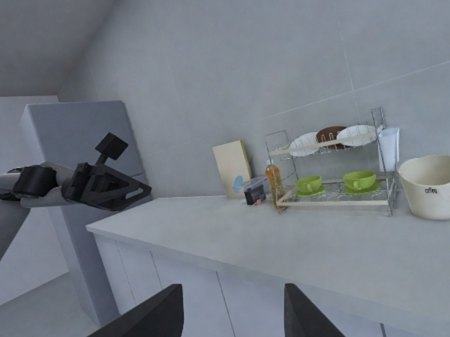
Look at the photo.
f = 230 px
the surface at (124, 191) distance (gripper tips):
38 centimeters.
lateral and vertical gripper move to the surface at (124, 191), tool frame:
22 centimeters left, 6 centimeters down.
